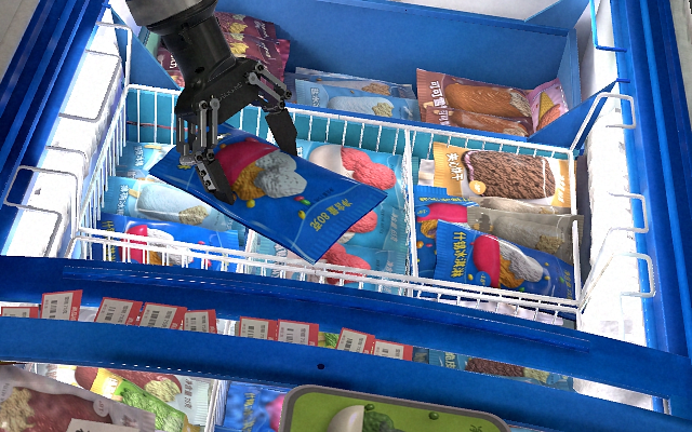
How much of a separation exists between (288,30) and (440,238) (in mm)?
533

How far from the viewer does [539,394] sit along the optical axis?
1.089 meters

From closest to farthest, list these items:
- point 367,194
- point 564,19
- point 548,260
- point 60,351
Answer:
point 60,351, point 367,194, point 548,260, point 564,19

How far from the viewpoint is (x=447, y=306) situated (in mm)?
1175

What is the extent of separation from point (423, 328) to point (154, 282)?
24.9 centimetres

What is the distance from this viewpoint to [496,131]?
68.14 inches

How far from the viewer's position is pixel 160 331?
3.571 feet

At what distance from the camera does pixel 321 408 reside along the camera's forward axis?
0.987 metres

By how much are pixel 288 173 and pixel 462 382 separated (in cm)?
25.1

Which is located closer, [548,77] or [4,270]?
[4,270]

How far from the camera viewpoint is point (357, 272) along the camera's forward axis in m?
1.415

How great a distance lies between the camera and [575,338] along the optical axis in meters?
1.165

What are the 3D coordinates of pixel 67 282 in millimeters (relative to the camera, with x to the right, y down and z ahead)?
(-255, 61, 1160)

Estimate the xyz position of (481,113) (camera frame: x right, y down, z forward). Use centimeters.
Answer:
(19.0, -14.3, 177.2)

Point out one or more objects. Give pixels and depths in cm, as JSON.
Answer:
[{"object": "blue ice cream packet", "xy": [289, 198], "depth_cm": 113.7}]

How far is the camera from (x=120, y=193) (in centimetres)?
156.2

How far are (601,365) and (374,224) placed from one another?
0.437 m

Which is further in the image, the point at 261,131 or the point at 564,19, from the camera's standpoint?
the point at 564,19
